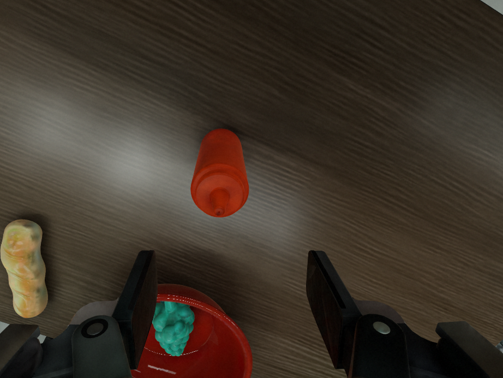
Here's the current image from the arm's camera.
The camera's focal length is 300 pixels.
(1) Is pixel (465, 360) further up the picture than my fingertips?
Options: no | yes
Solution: no
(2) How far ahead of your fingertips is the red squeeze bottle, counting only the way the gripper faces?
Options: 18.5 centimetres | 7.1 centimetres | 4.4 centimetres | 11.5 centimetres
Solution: 4.4 centimetres
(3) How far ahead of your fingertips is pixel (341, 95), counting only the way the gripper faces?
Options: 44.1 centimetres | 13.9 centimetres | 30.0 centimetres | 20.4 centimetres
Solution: 13.9 centimetres
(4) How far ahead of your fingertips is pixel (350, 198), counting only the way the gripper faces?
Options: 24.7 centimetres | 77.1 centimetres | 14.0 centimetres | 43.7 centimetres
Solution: 14.0 centimetres
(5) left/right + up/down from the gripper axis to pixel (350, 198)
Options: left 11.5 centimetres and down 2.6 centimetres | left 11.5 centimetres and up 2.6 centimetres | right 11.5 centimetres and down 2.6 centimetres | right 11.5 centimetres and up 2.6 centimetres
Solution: right 11.5 centimetres and down 2.6 centimetres
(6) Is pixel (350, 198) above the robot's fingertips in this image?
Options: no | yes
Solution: yes
